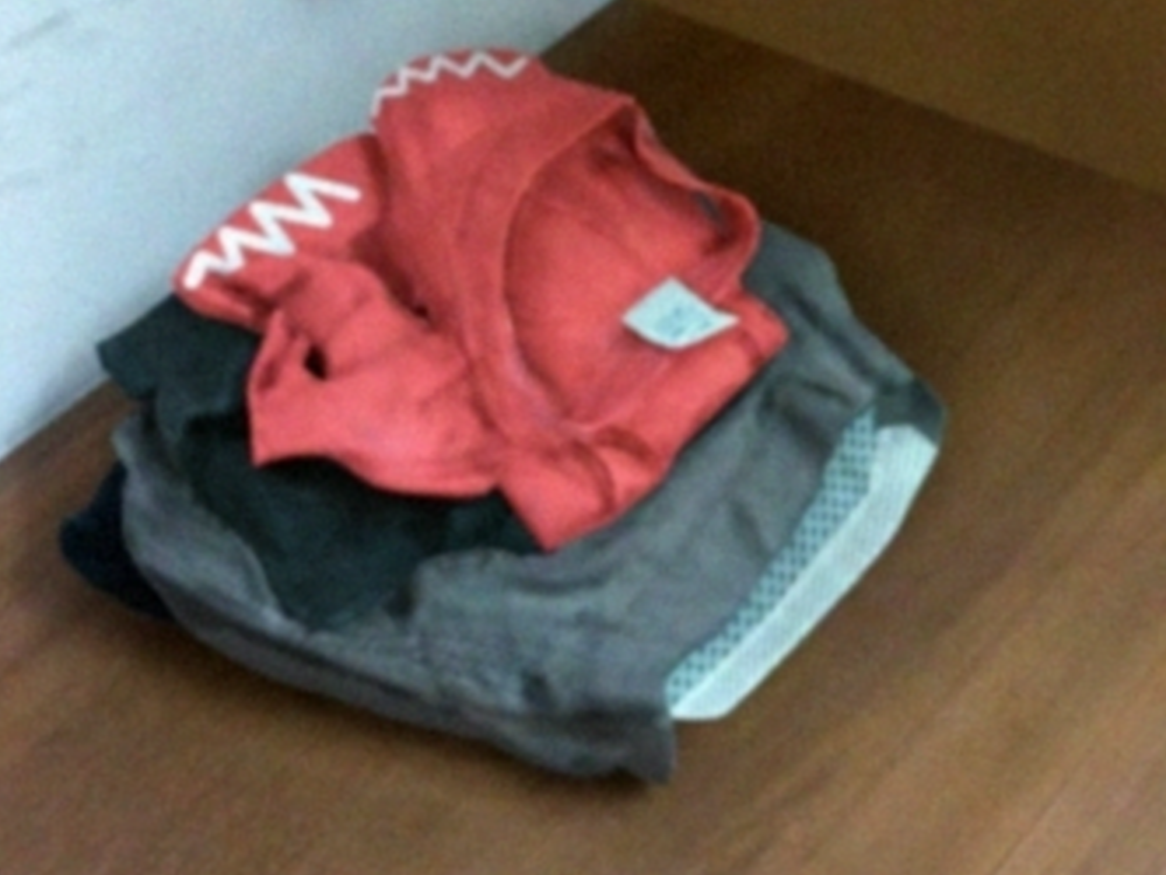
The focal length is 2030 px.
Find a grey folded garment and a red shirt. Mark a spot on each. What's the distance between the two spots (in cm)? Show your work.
Grey folded garment: at (705, 610), depth ≈ 79.3 cm
Red shirt: at (491, 306), depth ≈ 82.5 cm
Difference in the image plane ≈ 14.7 cm
Depth difference = 82.5 - 79.3 = 3.2 cm
Straight-line distance = √(difference in the image plane² + depth difference²) = √(14.7² + 3.2²) = 15.0 cm
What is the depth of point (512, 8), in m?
1.119
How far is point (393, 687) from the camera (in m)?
0.793
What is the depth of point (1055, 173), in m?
1.042
